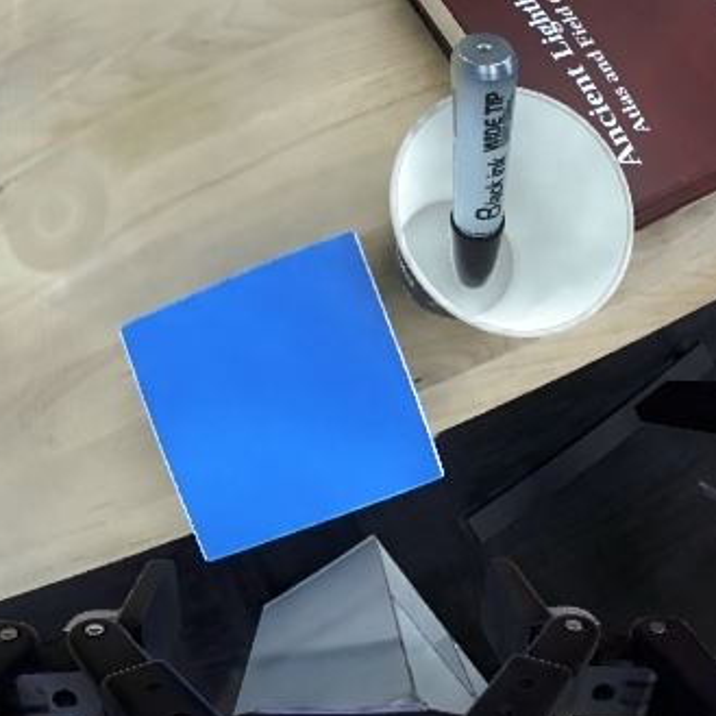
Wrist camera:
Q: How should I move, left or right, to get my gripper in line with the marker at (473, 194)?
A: right
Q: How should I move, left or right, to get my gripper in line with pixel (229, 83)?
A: left
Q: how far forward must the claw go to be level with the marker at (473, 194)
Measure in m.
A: roughly 0.048 meters
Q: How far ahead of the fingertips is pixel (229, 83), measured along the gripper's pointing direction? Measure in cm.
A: roughly 14.6 centimeters
